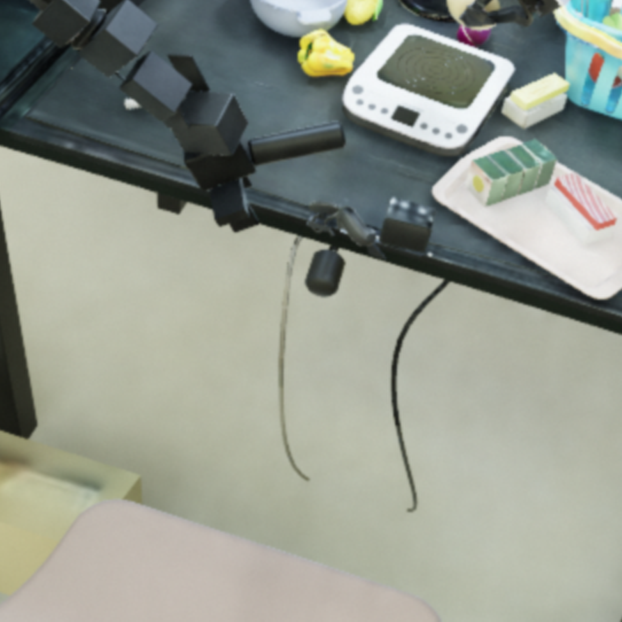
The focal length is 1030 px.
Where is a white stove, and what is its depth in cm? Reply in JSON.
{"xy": [459, 82], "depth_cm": 117.2}
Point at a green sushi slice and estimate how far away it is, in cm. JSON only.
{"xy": [518, 171], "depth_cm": 106.3}
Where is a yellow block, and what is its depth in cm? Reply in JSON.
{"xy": [552, 85], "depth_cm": 119.5}
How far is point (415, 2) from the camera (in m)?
1.320
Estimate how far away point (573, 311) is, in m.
1.009
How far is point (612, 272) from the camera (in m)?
1.031
